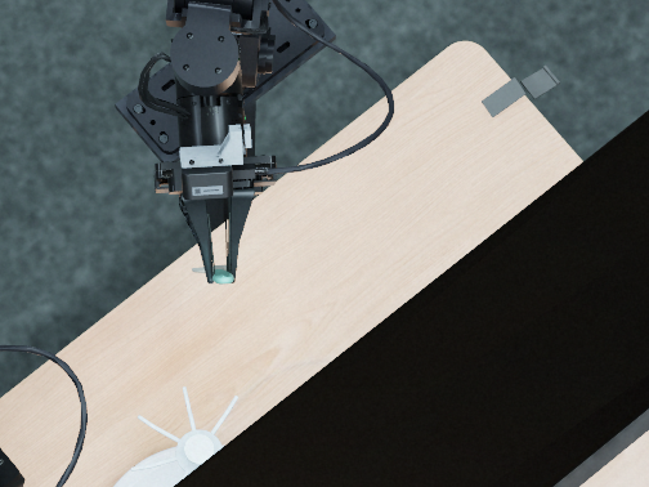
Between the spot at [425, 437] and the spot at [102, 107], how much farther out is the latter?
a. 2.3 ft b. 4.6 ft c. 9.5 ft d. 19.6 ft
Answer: c. 9.5 ft
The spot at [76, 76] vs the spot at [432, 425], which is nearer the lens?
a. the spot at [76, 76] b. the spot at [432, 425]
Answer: b. the spot at [432, 425]
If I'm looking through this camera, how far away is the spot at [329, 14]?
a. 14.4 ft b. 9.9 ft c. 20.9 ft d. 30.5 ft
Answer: a. 14.4 ft
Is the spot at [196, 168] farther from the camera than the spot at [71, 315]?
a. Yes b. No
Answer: b. No
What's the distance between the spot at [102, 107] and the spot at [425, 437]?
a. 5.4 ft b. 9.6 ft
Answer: b. 9.6 ft
